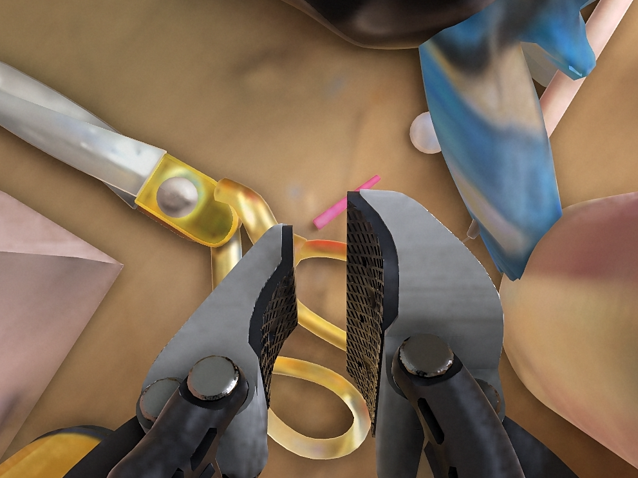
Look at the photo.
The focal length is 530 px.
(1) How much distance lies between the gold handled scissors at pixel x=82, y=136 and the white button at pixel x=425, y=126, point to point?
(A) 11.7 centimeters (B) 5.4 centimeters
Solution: (A) 11.7 centimeters
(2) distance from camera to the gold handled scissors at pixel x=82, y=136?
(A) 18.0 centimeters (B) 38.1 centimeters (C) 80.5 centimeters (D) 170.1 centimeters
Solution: (A) 18.0 centimeters
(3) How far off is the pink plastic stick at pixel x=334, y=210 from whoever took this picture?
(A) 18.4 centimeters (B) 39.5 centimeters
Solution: (A) 18.4 centimeters
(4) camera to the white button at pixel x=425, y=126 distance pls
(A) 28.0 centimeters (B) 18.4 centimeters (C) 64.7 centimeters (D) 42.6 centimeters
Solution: (B) 18.4 centimeters
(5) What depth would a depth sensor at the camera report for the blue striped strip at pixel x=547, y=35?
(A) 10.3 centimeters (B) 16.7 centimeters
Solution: (B) 16.7 centimeters
